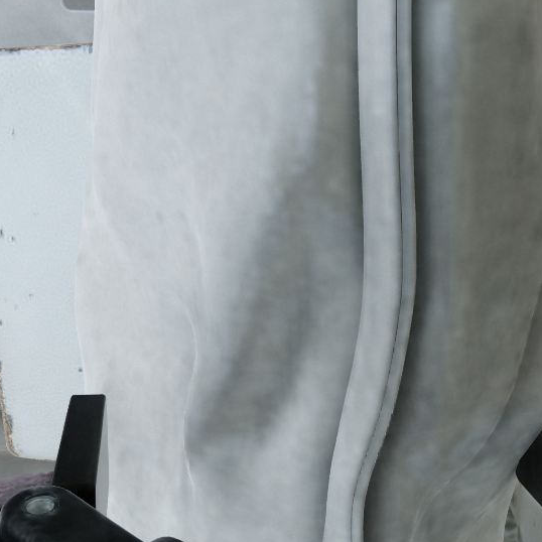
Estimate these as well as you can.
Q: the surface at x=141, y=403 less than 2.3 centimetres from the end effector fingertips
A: no
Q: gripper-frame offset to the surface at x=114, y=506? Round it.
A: 4 centimetres left; 3 centimetres down; 1 centimetre forward
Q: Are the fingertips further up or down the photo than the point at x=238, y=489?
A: up
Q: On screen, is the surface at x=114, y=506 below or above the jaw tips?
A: below
